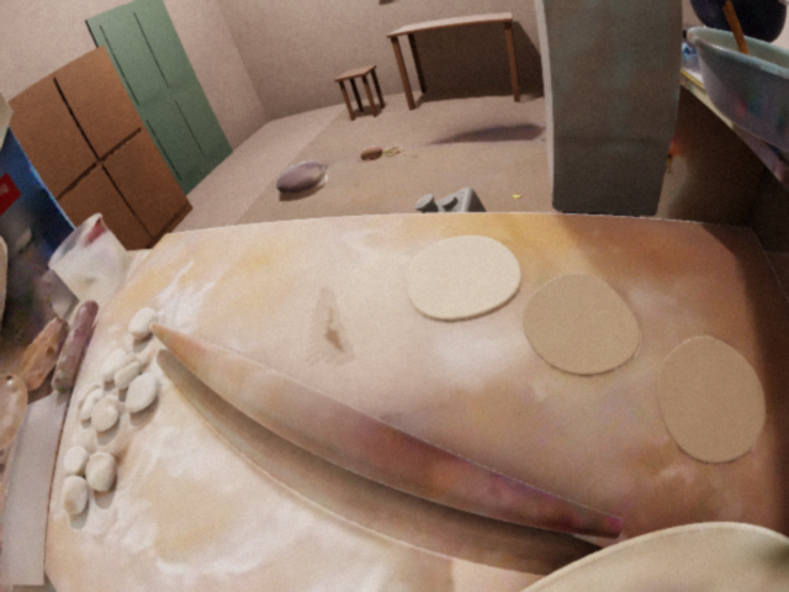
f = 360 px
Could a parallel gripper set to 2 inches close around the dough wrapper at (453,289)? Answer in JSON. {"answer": false}
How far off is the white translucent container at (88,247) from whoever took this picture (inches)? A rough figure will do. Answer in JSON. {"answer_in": 14}
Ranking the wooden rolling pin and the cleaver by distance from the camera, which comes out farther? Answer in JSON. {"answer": "cleaver"}
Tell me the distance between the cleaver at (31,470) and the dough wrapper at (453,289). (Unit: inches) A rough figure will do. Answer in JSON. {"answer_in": 17}
